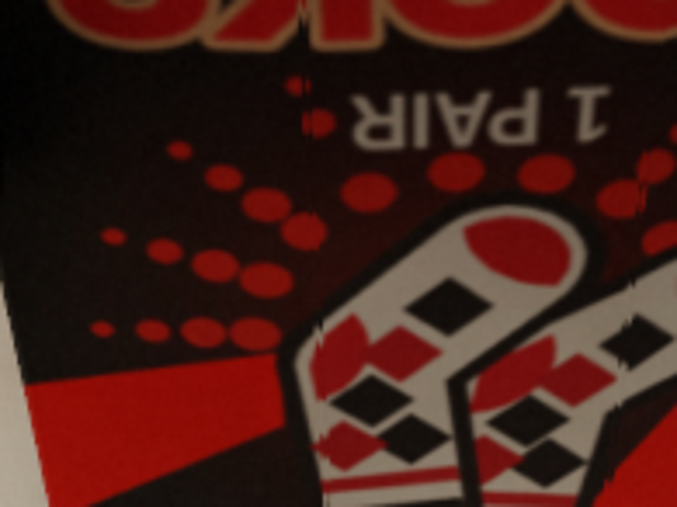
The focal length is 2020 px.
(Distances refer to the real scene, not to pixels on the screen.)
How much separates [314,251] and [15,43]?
0.03 m

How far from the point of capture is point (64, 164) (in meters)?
0.13

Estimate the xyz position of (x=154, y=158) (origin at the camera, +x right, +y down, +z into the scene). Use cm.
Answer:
(-1.2, -0.6, 12.9)

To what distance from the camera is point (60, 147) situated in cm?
12.9

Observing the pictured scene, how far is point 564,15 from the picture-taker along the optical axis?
120 mm

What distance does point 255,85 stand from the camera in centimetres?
12.4

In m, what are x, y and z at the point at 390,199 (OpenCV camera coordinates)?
(0.003, -0.003, 0.131)

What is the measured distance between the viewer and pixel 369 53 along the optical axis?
12.2 centimetres

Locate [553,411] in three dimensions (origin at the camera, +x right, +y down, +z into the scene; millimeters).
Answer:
(16, 11, 148)

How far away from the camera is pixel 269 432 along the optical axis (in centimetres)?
15.0

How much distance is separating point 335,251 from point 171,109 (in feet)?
0.05

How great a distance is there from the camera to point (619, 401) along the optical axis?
0.484 feet

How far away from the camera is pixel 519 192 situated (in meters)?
0.13

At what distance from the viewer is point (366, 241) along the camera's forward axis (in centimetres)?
13.4
